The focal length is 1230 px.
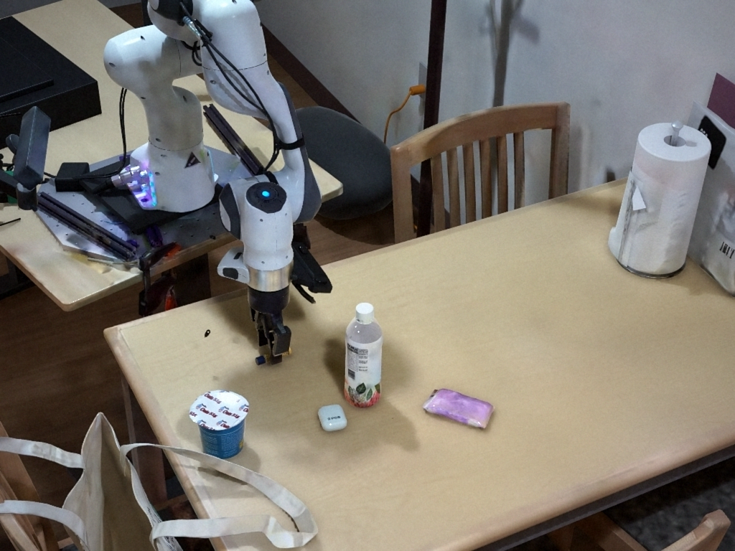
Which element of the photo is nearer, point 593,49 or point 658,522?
point 658,522

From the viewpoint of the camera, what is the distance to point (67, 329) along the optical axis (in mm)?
3519

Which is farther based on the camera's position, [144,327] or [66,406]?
[66,406]

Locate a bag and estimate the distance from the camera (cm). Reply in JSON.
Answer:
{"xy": [96, 508], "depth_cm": 210.4}

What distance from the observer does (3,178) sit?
1.87 m

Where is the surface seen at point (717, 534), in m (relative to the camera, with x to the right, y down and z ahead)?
(0.538, 0.399, 1.885)

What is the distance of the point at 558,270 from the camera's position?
252.0cm

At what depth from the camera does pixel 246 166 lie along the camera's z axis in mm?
2716

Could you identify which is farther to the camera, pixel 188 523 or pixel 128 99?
pixel 128 99

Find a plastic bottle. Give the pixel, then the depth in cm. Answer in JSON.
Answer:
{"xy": [362, 370], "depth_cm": 212.9}

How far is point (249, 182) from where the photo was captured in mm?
2135

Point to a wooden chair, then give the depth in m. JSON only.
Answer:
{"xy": [461, 129], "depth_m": 2.789}

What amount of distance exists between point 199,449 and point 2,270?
1852 millimetres

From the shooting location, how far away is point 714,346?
2.34 m

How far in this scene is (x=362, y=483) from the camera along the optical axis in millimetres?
2049

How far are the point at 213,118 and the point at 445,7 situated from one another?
680mm

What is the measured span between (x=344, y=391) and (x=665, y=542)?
70.8 cm

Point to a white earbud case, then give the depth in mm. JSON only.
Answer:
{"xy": [332, 422], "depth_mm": 2132}

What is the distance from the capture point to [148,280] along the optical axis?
2.45 meters

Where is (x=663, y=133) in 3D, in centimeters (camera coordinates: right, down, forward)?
(58.0, -27.8, 240.3)

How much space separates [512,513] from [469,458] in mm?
136
